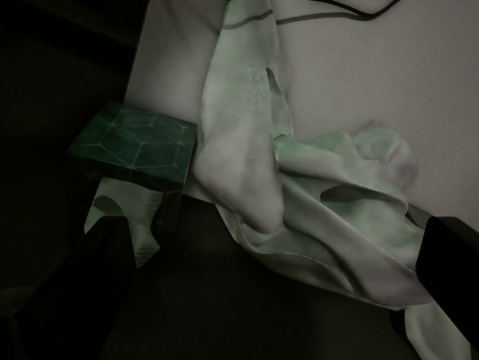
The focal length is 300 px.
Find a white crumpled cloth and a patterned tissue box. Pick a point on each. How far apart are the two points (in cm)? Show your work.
White crumpled cloth: at (270, 209), depth ~ 38.6 cm
Patterned tissue box: at (109, 140), depth ~ 29.7 cm
Offset across the image ~ 18.4 cm
Depth offset = 38.6 - 29.7 = 8.9 cm
Distance = sqrt(offset across the image**2 + depth offset**2) = sqrt(18.4**2 + 8.9**2) = 20.4 cm
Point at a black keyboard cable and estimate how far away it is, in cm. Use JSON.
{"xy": [382, 10], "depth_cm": 32.4}
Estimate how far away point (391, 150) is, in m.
0.306
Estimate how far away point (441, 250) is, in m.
0.080
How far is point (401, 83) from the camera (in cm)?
37.5
